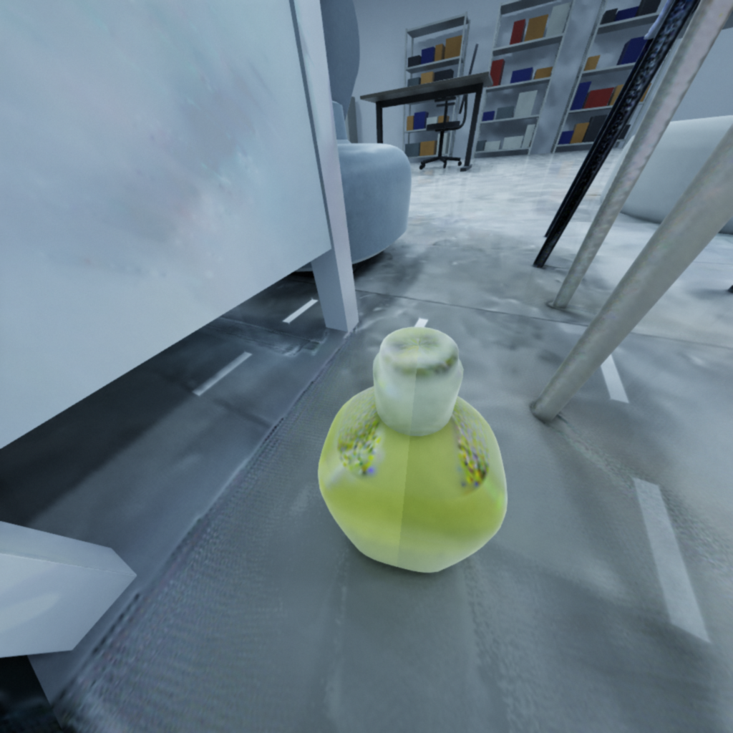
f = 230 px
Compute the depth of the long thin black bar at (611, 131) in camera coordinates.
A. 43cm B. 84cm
A
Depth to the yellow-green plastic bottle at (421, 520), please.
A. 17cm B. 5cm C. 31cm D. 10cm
D
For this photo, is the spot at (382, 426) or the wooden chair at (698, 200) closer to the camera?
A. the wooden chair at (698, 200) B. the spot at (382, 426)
B
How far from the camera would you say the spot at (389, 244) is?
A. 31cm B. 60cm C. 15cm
B
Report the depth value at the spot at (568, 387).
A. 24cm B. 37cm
A
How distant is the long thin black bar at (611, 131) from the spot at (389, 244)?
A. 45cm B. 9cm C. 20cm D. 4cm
A
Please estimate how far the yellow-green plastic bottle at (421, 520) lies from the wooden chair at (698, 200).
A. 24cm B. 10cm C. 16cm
A
